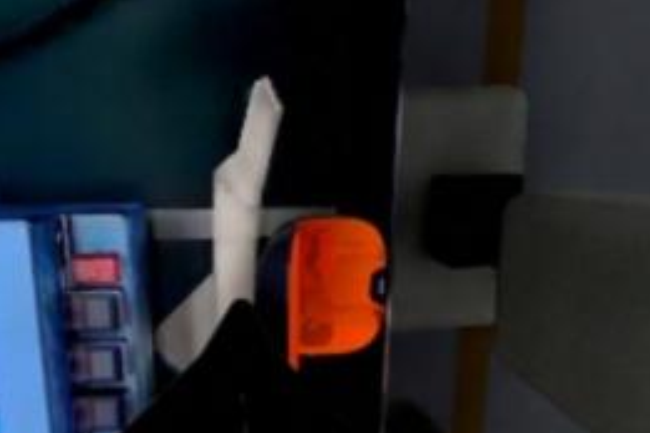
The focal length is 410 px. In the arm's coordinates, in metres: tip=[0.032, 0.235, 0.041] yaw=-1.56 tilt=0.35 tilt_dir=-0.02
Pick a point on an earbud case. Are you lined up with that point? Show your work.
Earbud case: at (322, 289)
Spot straight below the gripper: (241, 264)
Gap right in the image ~ 0.031 m
Gap up in the image ~ -0.007 m
Image right, in the arm's axes = (cos(yaw), sin(yaw)) = (cos(-1.56), sin(-1.56)) = (0.011, -1.000)
Image up, in the arm's axes = (-sin(yaw), cos(yaw)) = (1.000, 0.011)
Move = gap right * image right + gap up * image up = 0.031 * (0.011, -1.000) + (-0.007) * (1.000, 0.011) = (-0.007, -0.031) m
New position = tip + move = (0.032, 0.235) + (-0.007, -0.031) = (0.025, 0.204) m
Length of the move = sqrt((-0.007)**2 + (-0.031)**2) = 0.032 m
Lined up (within 0.02 m)? 0.032 >= 0.02, so no
